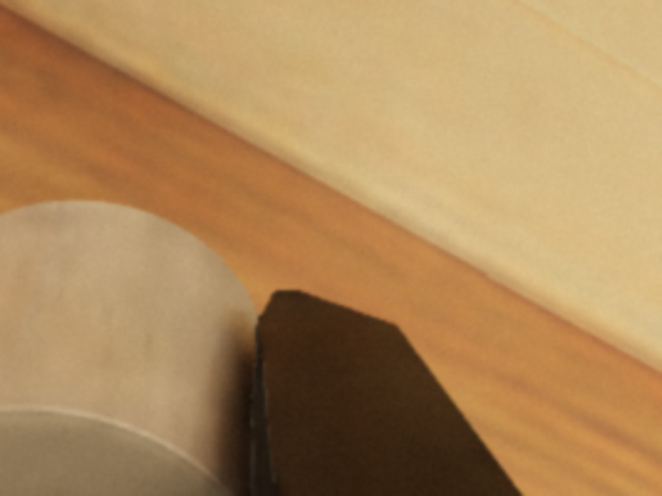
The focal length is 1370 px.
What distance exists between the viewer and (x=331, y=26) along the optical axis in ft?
0.539

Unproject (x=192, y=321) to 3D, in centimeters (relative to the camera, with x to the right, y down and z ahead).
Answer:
(-0.9, 0.5, 8.9)

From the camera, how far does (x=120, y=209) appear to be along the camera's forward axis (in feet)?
0.322

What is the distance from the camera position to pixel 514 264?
0.180 m

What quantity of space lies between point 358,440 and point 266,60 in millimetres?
96

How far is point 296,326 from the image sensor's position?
0.090 meters

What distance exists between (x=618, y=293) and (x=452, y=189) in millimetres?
27

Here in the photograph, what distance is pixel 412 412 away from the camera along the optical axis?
7.9cm

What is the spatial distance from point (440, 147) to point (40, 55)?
5.0cm

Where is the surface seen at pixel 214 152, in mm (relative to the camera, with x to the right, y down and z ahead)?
(-15, -12, 170)

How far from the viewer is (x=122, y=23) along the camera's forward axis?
0.162 m

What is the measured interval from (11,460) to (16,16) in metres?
0.097

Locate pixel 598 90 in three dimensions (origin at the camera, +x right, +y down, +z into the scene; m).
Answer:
(0.032, -0.019, 0.170)

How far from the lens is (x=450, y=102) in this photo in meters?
0.169

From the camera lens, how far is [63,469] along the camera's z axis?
74 mm

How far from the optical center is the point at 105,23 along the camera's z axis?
162 mm
